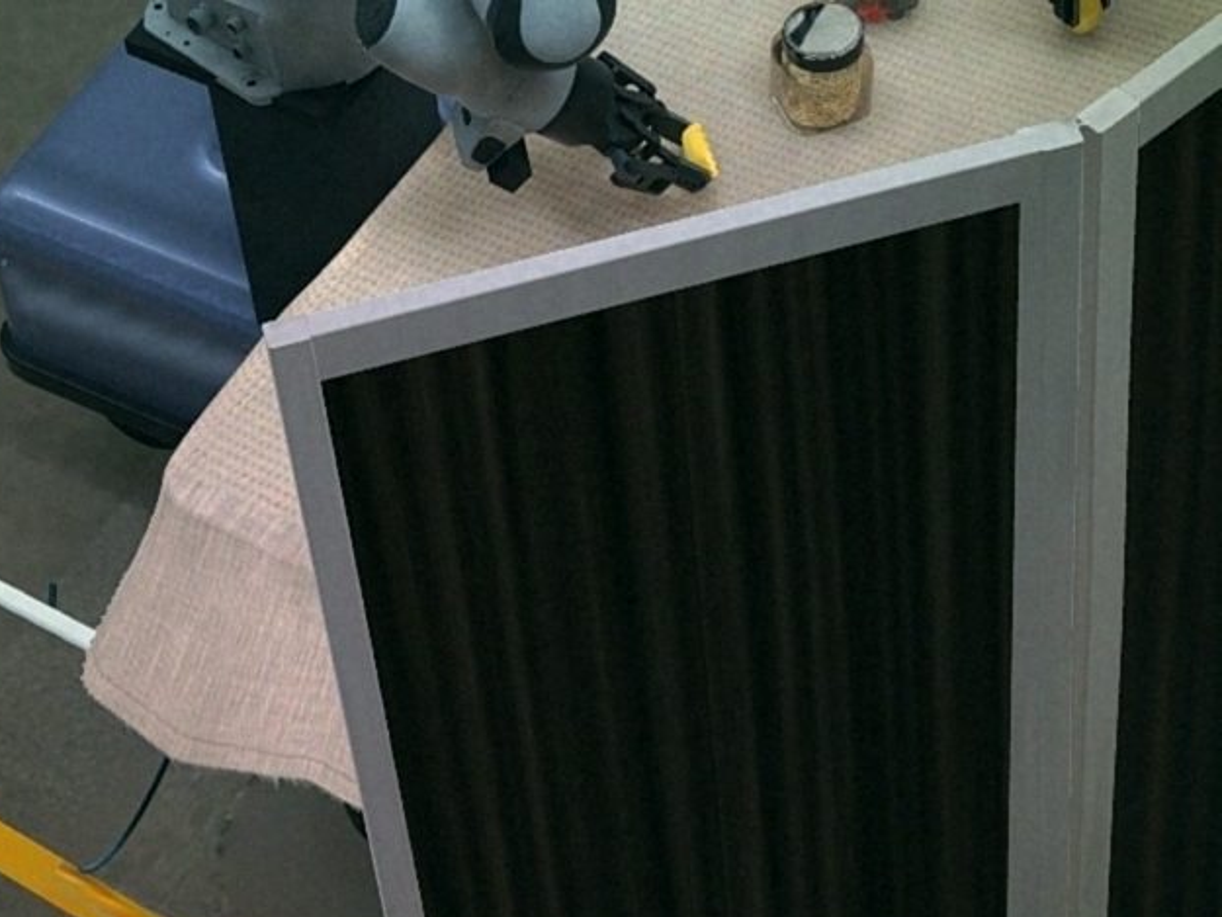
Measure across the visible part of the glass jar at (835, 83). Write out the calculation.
Actual span ≈ 9.1 cm
Opposite edges: (768, 83), (873, 83)
Apparent span = 873 - 768 = 105 px
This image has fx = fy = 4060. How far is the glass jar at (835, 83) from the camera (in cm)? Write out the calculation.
Distance = focal length * actual span / apparent span = 4060 * 9.1 / 105 = 351.9 cm
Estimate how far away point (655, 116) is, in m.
3.353
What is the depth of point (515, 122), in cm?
323.7
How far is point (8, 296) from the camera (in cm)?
402.3
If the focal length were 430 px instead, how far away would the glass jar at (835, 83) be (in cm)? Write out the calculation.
Distance = focal length * actual span / apparent span = 430 * 9.1 / 105 = 37.3 cm
